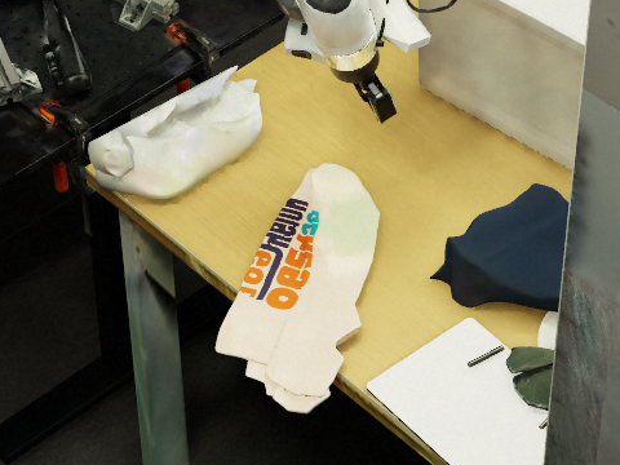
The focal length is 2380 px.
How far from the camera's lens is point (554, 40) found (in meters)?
3.430

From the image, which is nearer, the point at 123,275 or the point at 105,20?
the point at 105,20

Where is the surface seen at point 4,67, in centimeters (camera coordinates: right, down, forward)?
(-47.0, -25.4, 365.7)

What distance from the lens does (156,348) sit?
3867mm

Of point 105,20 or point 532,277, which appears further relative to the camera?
point 105,20

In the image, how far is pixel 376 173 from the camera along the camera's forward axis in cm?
359.4

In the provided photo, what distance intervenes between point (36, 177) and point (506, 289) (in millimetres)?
1353

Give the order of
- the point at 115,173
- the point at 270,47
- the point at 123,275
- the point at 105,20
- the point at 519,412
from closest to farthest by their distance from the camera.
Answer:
the point at 519,412 < the point at 115,173 < the point at 105,20 < the point at 123,275 < the point at 270,47

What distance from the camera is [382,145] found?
3.636 meters

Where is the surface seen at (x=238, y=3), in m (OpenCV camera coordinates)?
(-0.116, -0.370, 3.831)

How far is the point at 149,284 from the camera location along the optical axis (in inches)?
147.68

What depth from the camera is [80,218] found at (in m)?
4.459

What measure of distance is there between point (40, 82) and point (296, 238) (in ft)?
1.661

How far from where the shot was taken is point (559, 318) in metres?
2.833

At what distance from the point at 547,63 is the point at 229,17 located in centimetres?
58.4

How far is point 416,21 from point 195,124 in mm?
459

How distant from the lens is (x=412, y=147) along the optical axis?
363.1cm
